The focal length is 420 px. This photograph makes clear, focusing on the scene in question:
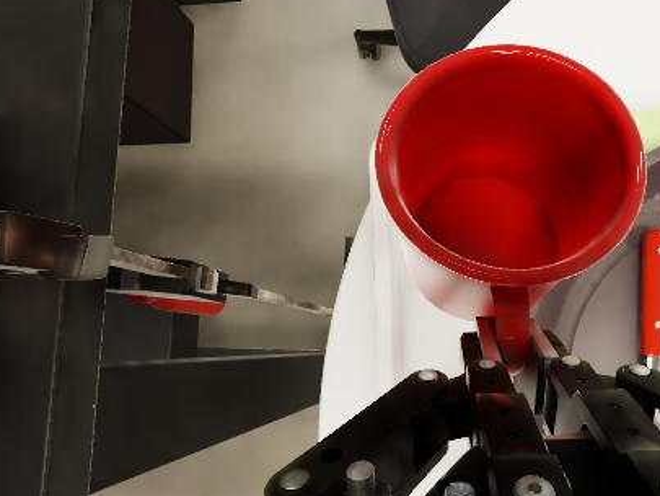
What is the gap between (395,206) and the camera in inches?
5.40

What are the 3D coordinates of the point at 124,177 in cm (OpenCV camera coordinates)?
(-50.9, -16.0, 135.9)

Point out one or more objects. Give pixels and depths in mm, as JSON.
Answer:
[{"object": "red cup", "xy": [501, 224], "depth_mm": 206}]

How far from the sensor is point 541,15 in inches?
12.68

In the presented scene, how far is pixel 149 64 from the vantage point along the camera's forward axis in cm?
119.8

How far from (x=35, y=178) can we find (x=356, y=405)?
21.3cm

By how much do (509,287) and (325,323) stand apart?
37.99 inches

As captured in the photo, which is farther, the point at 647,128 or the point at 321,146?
the point at 321,146

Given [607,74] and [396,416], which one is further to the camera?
[607,74]

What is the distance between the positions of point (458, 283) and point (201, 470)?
45.65 inches

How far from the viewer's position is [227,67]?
52.64 inches

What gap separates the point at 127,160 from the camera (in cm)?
136.7

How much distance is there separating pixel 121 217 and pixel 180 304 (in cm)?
106.5

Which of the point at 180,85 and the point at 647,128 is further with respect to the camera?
the point at 180,85

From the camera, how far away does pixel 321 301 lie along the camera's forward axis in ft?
3.595

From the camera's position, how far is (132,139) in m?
1.327

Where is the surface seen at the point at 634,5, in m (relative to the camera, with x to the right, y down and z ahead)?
(0.233, -0.180, 0.300)

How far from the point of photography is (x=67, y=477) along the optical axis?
0.629 feet
